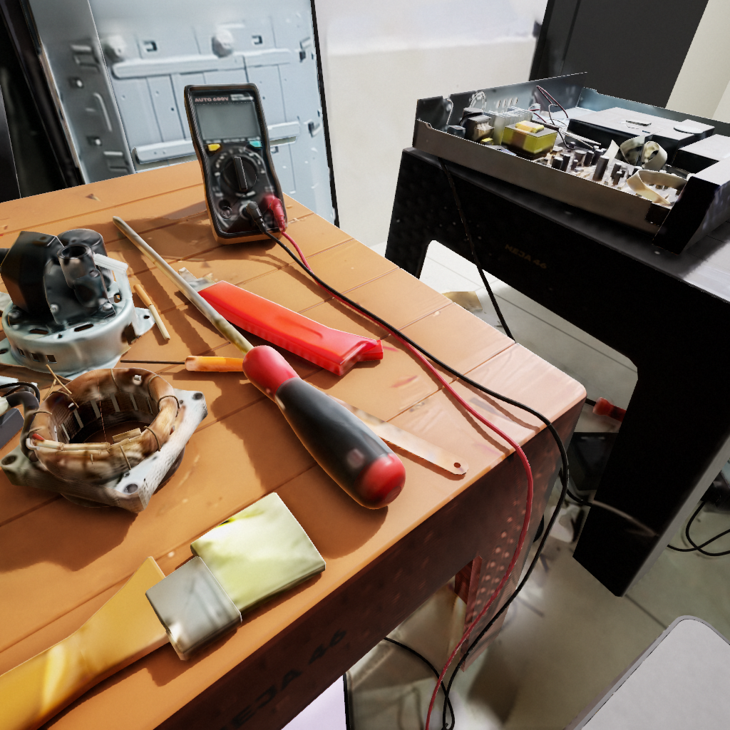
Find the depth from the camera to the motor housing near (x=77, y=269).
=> 280 millimetres
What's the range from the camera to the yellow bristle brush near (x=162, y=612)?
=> 187 millimetres
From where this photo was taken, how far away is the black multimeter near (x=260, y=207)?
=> 413 millimetres
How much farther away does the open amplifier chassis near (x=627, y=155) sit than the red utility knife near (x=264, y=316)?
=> 251 millimetres
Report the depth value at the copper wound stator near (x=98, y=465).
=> 211 millimetres
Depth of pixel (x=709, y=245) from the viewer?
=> 479 millimetres
